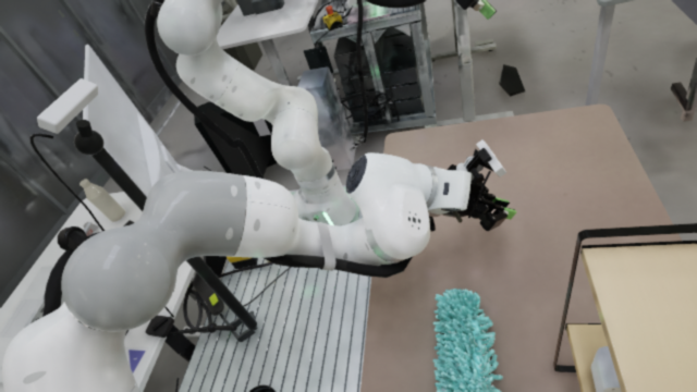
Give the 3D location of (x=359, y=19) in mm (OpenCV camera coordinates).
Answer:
(56, -859, 1983)

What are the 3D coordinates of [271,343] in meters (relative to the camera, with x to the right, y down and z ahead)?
(-0.190, 0.366, 1.012)

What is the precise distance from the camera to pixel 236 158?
2.246m

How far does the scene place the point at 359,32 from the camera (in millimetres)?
2031

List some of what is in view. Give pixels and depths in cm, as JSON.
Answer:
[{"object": "bottle", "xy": [101, 196], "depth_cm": 133.5}, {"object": "teal duster", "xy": [466, 374], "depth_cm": 65.4}]

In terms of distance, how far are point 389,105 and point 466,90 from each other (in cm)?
44.8

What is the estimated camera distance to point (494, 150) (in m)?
1.070

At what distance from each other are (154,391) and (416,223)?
1.754 meters

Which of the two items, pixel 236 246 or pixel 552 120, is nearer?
pixel 236 246

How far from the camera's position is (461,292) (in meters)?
0.754

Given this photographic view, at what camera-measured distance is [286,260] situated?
1.951 ft

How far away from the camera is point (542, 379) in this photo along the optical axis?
0.674 m

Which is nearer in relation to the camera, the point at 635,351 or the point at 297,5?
the point at 635,351

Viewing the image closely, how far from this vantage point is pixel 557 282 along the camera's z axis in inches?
30.76

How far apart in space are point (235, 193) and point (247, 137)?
1961mm

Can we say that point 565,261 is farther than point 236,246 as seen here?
Yes

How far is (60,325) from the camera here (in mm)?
411

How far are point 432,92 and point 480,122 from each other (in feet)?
4.944
